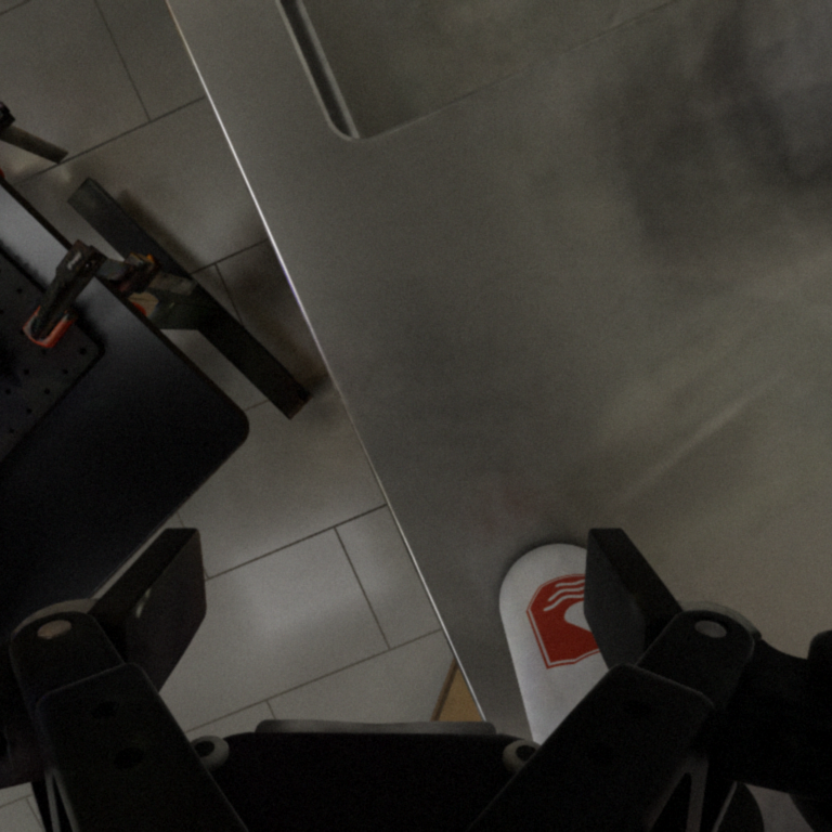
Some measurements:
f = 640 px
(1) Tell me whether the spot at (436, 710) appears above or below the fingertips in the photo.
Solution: below
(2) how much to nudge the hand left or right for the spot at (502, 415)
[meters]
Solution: 0.067 m to the right
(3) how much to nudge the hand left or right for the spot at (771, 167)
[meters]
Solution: 0.256 m to the right
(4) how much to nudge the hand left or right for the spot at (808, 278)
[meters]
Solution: 0.287 m to the right
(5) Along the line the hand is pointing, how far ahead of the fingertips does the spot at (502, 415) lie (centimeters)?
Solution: approx. 31.8 cm
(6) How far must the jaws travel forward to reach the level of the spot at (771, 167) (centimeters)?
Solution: approx. 33.7 cm
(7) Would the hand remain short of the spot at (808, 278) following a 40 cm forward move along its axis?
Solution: no
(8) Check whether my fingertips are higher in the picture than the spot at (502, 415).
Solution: no
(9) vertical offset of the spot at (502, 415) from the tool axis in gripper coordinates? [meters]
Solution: 0.043 m down
